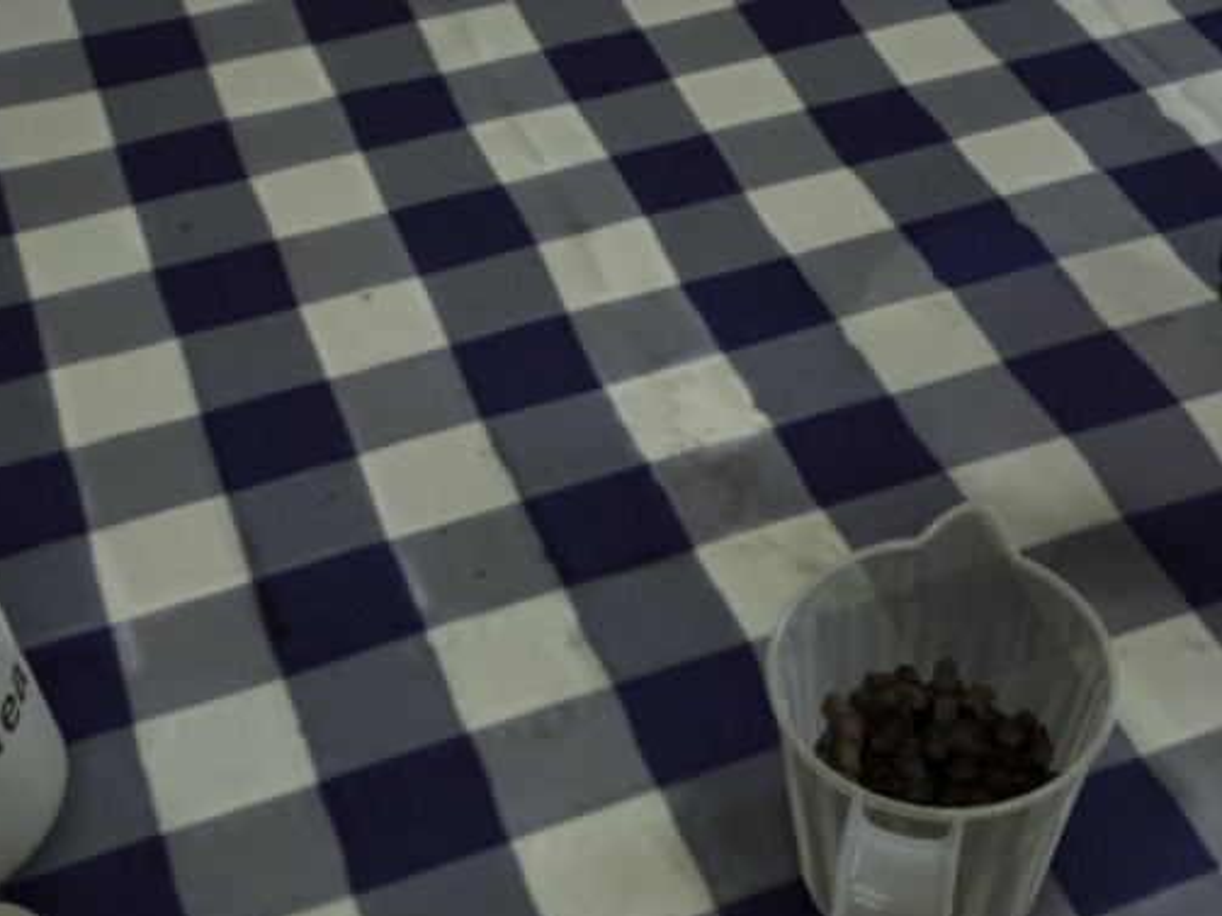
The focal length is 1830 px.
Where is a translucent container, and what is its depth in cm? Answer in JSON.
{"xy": [926, 863], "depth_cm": 41.0}
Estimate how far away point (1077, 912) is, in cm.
49.0
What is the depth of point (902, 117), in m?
0.729
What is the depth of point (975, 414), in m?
0.617
